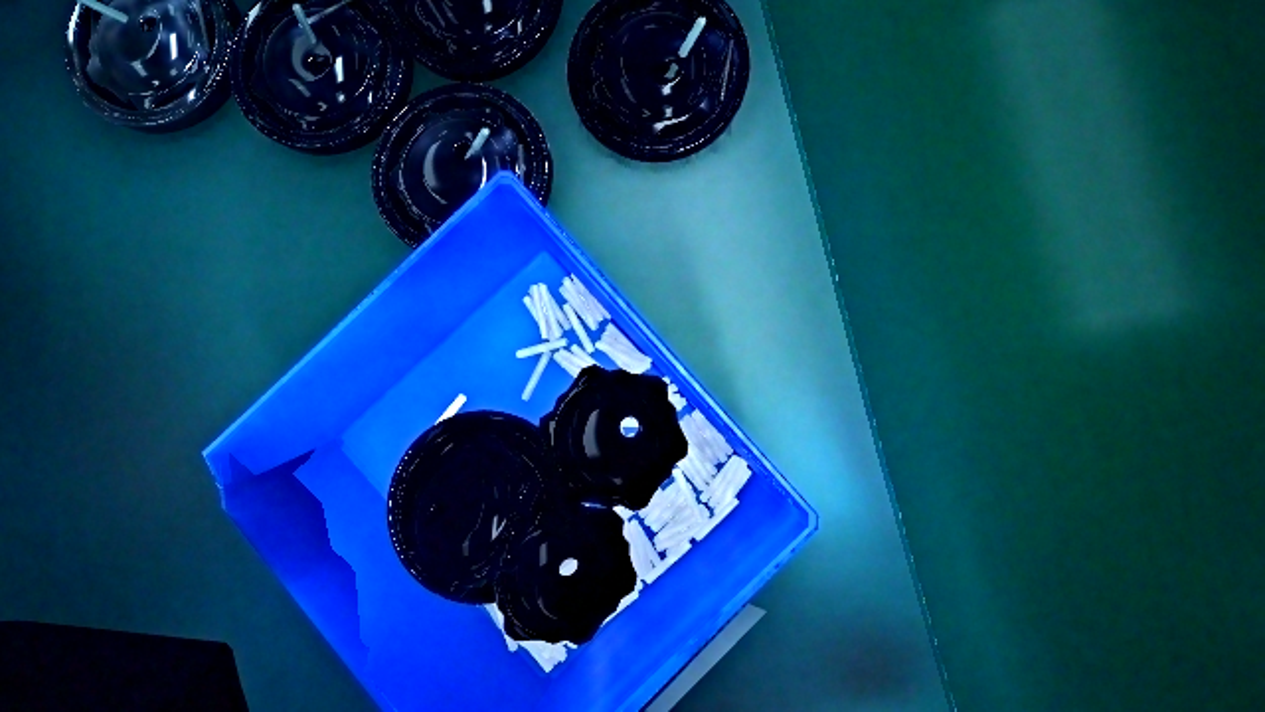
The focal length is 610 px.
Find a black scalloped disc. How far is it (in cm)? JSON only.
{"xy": [591, 398], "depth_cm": 19.0}
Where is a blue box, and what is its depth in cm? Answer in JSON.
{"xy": [473, 293], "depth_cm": 19.8}
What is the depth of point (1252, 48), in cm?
23.1
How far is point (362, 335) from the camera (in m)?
0.16
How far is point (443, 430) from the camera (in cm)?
20.2
